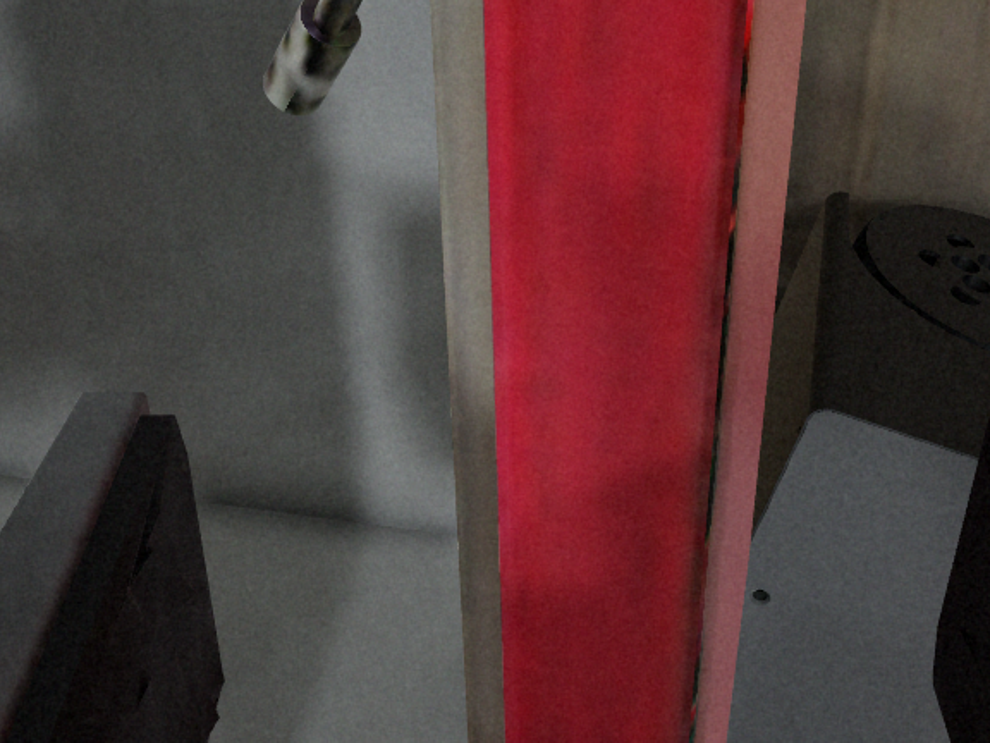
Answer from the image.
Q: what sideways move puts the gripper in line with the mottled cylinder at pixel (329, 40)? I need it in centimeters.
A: About 2.4 centimeters to the left.
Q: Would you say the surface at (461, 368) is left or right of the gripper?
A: Left, as far as I can tell.
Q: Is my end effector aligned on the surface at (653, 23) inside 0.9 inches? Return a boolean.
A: false
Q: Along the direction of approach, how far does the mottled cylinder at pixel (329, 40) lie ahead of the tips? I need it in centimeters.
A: Approximately 6.4 centimeters.
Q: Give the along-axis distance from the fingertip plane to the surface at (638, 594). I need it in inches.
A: About 0.4 inches.
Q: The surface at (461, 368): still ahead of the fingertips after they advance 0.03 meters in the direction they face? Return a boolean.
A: true
